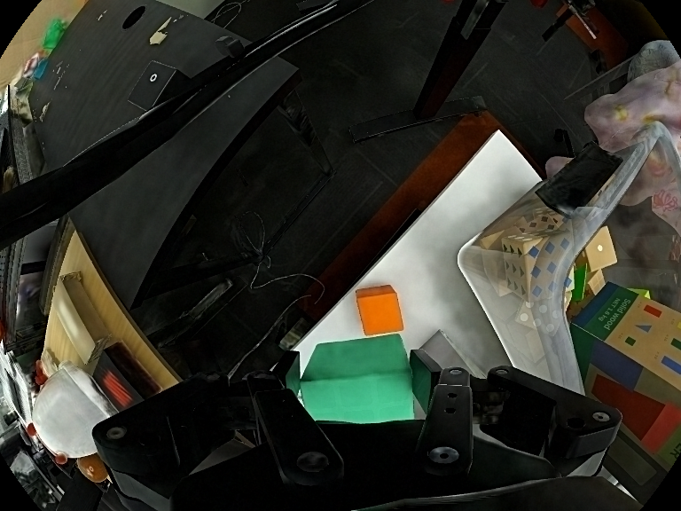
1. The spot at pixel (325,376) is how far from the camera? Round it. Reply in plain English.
Somewhere near 13 centimeters.
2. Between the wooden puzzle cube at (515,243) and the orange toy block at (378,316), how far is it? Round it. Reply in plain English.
It comes to 20 centimeters.
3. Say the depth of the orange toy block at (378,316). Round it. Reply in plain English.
I'd say 36 centimeters.
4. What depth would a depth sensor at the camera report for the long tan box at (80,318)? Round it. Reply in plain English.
Around 32 centimeters.
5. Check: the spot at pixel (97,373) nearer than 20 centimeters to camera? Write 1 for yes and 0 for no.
0
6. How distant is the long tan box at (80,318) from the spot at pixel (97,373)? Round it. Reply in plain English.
approx 10 centimeters
